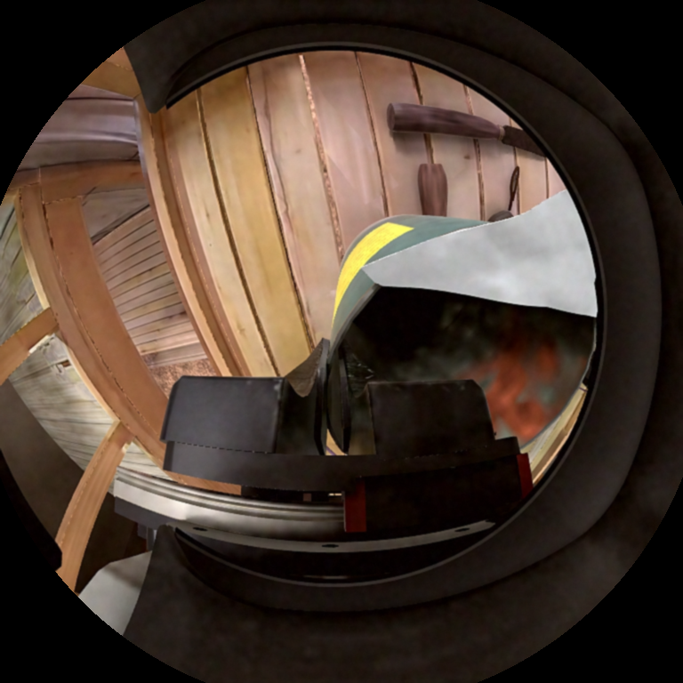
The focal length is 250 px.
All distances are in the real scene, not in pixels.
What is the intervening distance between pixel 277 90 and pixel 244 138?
8.8cm

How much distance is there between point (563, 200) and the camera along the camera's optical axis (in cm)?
6.4

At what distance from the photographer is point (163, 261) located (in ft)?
4.605

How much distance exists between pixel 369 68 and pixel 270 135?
0.587 ft

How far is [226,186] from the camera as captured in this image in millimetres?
296

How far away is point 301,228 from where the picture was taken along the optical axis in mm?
340

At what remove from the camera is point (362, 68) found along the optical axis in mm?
206

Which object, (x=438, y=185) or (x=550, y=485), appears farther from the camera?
(x=438, y=185)

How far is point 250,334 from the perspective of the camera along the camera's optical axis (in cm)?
43.0

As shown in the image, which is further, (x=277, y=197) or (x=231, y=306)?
(x=231, y=306)

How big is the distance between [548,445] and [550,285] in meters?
1.165

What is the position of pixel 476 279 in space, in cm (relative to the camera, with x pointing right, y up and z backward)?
(5.0, 2.3, -8.2)

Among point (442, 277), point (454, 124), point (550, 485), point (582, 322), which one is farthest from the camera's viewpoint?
point (454, 124)

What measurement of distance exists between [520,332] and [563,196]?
0.151 meters

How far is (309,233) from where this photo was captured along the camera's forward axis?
34.5 cm

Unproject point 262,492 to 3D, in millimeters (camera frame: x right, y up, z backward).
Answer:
(-25, -49, -69)

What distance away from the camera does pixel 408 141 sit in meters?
0.273
